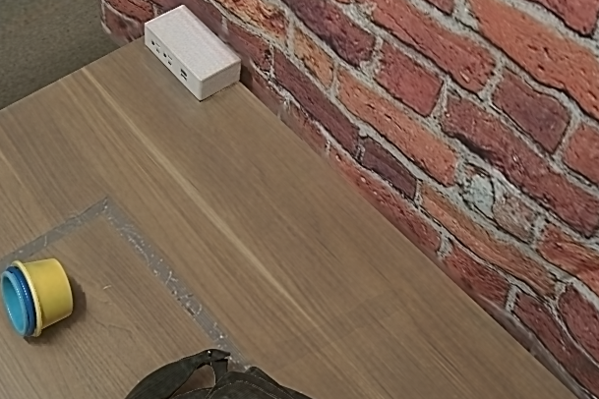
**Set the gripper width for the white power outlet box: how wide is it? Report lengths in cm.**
Approximately 8.2 centimetres

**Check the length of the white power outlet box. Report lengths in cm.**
Approximately 14.6 centimetres

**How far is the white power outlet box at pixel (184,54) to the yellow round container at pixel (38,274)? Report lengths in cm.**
Approximately 39.6 centimetres

